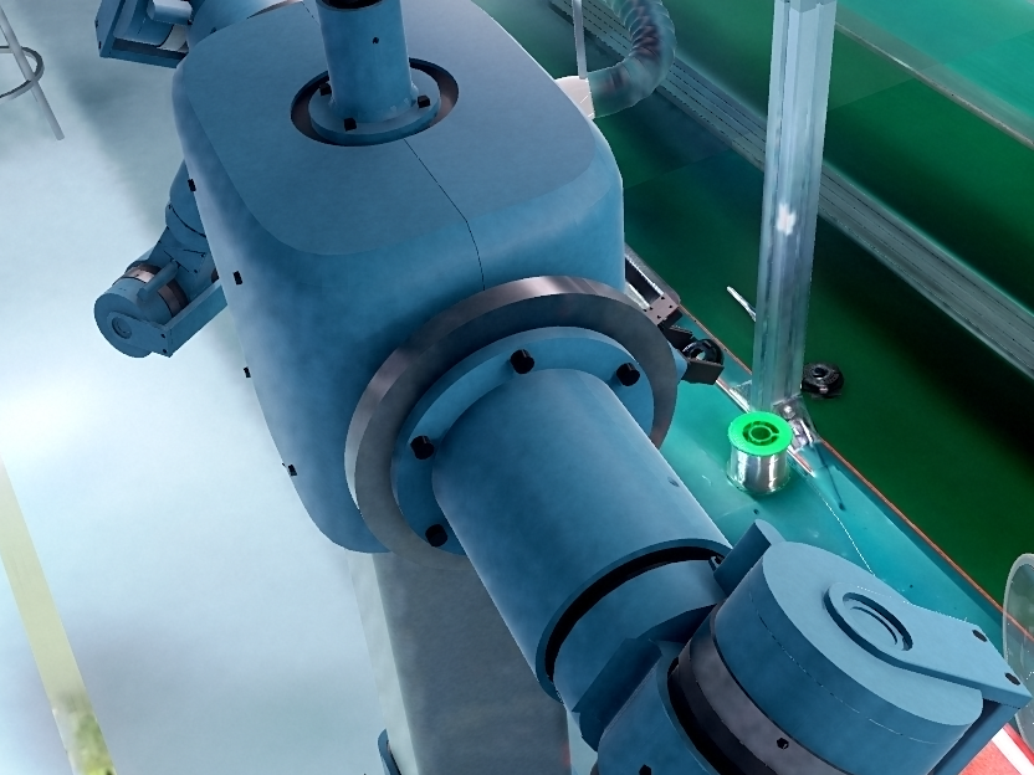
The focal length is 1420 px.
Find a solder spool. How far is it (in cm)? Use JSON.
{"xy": [753, 471], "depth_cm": 147.8}
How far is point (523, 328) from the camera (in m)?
0.664
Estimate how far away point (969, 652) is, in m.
0.535
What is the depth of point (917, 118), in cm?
197.1
